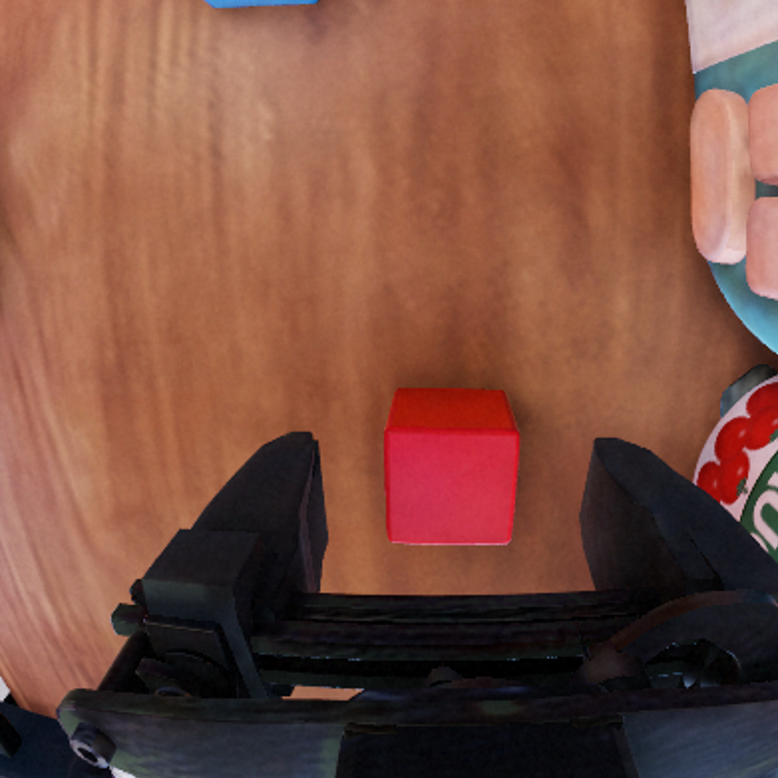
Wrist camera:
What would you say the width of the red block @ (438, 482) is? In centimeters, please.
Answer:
2.9 centimeters
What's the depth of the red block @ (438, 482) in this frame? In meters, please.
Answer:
0.119 meters
